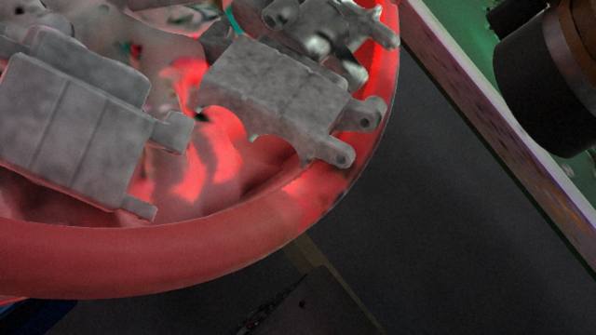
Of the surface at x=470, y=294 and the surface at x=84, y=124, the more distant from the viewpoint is the surface at x=470, y=294.
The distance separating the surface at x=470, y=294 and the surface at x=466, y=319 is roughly 6.1 cm.
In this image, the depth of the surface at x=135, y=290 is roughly 36.4 cm.
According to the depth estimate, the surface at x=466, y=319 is 164.6 cm from the camera.
